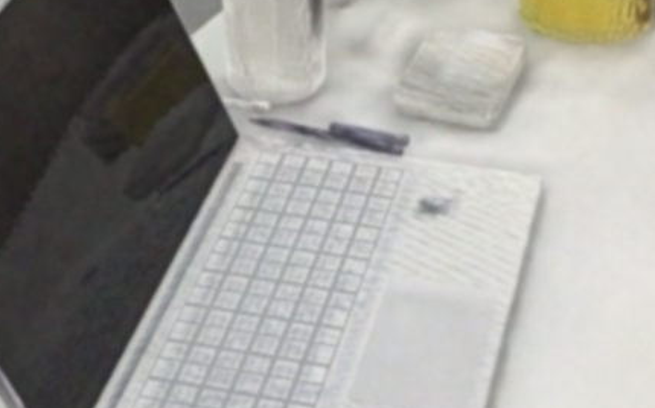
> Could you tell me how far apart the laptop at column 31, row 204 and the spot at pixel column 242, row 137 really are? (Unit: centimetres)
In the real scene, the laptop at column 31, row 204 and the spot at pixel column 242, row 137 are separated by 28.6 centimetres, point to point.
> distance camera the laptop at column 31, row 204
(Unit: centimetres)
The distance between the lens and the laptop at column 31, row 204 is 99.2 centimetres.
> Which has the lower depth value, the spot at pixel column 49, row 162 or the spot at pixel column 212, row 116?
Between the spot at pixel column 212, row 116 and the spot at pixel column 49, row 162, the nearer to the camera turns out to be the spot at pixel column 49, row 162.
